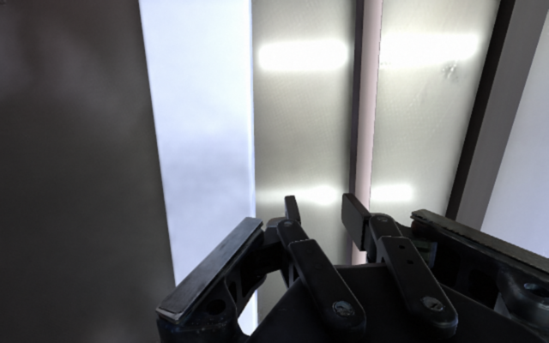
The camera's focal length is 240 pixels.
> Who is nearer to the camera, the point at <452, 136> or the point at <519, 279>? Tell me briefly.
The point at <519, 279>, it seems.
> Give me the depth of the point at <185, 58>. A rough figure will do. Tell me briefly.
Depth: 17 cm.
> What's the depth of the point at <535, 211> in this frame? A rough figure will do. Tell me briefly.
Somewhere near 23 cm.
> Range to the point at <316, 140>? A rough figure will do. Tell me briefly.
21 cm or so.
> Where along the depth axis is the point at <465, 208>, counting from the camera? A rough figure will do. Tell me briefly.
21 cm, roughly.
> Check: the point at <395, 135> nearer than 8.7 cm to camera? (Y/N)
N.
